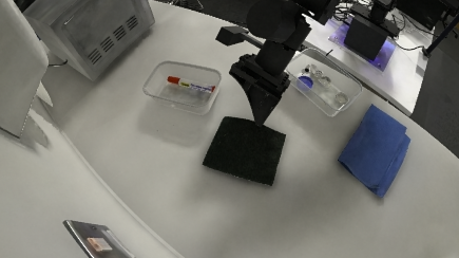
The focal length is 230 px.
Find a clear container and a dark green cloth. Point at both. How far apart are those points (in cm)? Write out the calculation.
Clear container: pixel (355, 91), depth ≈ 48.1 cm
Dark green cloth: pixel (246, 155), depth ≈ 44.3 cm
Difference across the image ≈ 29.8 cm
Depth difference = 48.1 − 44.3 = 3.8 cm
Straight-line distance = √(difference across the image² + depth difference²) = √(29.8² + 3.8²) = 30.0 cm
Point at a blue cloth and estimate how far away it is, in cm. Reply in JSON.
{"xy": [364, 160], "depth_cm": 44.4}
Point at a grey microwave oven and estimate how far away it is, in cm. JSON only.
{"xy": [94, 18], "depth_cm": 41.1}
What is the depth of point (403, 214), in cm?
40.8
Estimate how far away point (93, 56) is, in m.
0.481
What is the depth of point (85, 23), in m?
0.399
